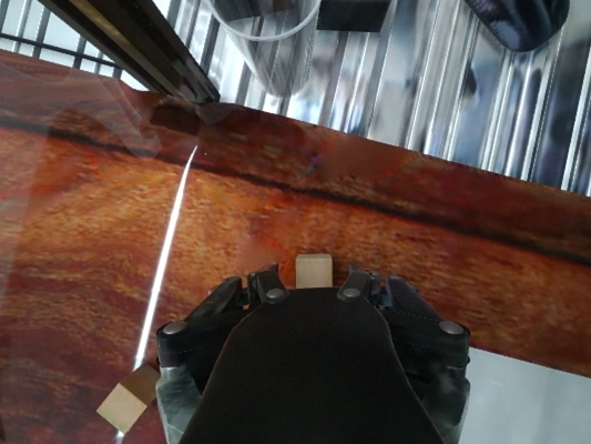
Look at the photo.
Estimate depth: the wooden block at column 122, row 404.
203 millimetres.
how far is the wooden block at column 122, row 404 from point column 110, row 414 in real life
12 millimetres.
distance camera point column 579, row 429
196 millimetres.
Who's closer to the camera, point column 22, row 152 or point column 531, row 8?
Point column 531, row 8.
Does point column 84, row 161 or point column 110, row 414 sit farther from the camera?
Point column 84, row 161.
